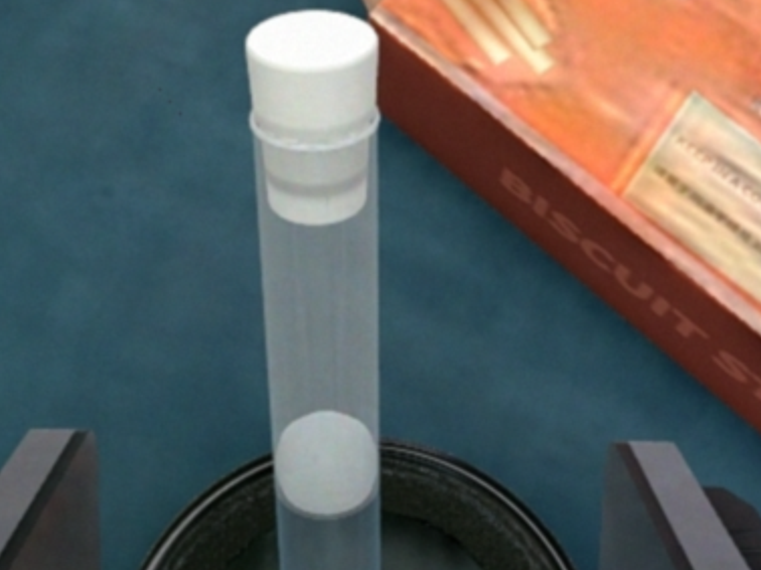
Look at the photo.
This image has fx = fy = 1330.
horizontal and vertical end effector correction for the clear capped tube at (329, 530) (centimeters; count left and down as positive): [0, 4]
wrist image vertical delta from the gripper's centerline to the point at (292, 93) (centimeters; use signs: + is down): -4
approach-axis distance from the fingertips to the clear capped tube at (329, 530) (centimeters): 7
